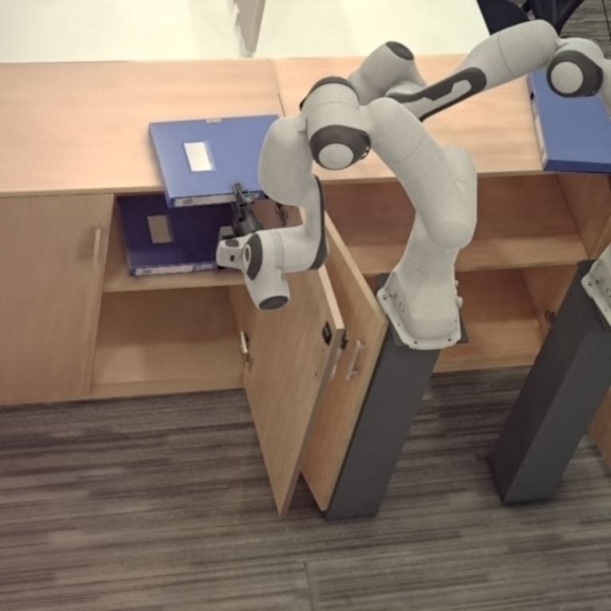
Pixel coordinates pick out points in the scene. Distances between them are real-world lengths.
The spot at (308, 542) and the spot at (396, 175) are 1.30 m apart.
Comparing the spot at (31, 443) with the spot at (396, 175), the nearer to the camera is the spot at (396, 175).
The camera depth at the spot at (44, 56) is 4.24 m.
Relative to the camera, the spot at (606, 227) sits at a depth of 4.35 m.
